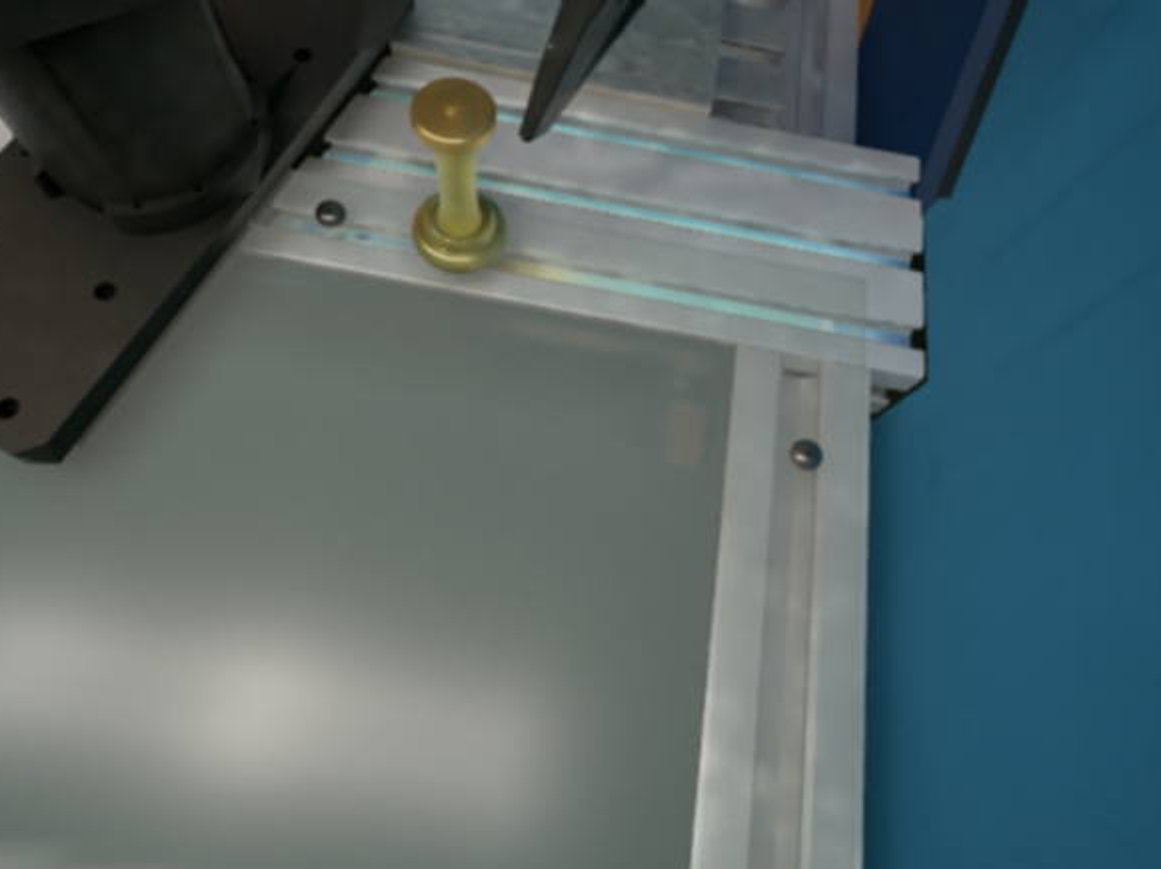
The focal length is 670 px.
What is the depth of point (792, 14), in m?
0.302
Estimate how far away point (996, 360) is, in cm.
18.1
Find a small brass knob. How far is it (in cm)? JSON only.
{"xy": [452, 108], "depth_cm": 16.4}
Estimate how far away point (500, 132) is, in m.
0.232
